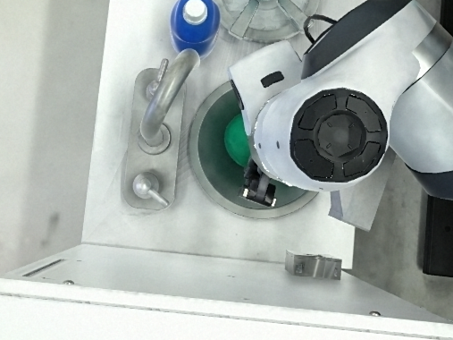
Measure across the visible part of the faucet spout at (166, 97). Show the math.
Actual size ≈ 10.4 cm
Endpoints: (145, 141), (191, 48)
Size in the image = √((191 - 145)² + (141 - 48)²) = 104 px
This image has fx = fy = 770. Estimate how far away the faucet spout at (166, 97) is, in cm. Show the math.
Depth = focal length · actual size / size in the image = 770 · 10.4 / 104 = 77.0 cm
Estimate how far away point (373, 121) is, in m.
0.547
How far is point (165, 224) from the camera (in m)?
0.861
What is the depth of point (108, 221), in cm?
86.2
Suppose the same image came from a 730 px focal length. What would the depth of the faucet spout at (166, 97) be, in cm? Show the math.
Depth = focal length · actual size / size in the image = 730 · 10.4 / 104 = 73.0 cm
